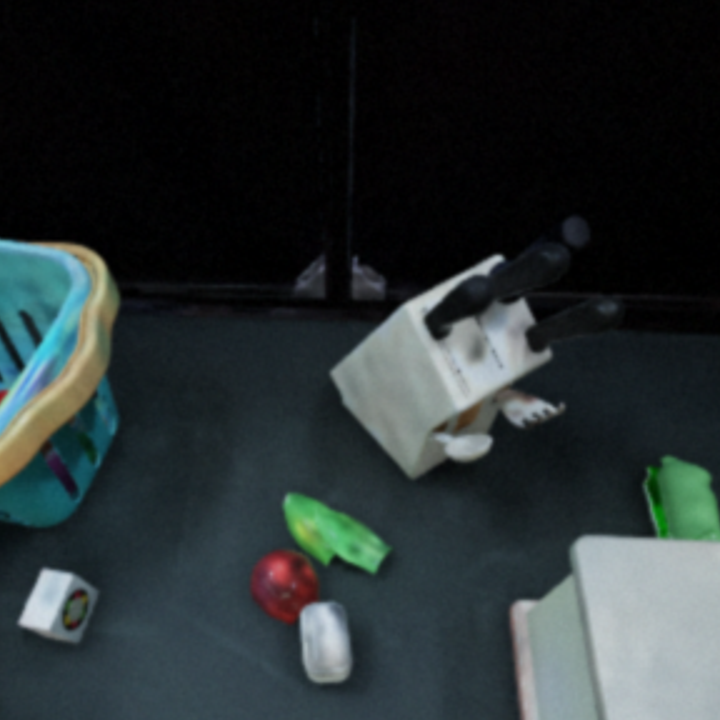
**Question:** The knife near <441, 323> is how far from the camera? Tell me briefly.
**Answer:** Roughly 0.273 meters from the viewpoint.

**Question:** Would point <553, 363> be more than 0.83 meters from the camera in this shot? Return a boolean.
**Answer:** false

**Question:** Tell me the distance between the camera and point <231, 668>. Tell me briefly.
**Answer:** Looks like 0.259 meters.

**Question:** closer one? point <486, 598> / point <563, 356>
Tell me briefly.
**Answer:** Closer: point <486, 598>

